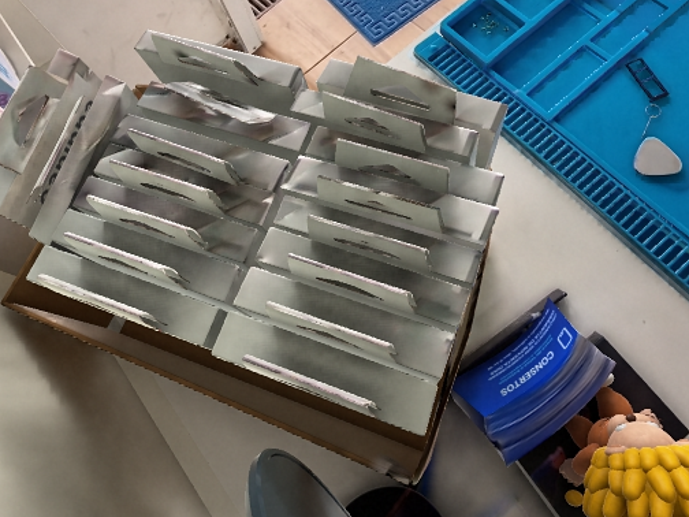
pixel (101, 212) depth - 24.4 cm
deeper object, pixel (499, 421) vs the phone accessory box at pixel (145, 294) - Pixel (499, 421)
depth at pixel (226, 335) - 23.0 cm
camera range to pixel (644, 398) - 35.5 cm
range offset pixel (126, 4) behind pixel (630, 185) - 94.0 cm
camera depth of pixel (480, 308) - 39.8 cm
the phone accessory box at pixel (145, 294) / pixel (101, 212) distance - 4.1 cm
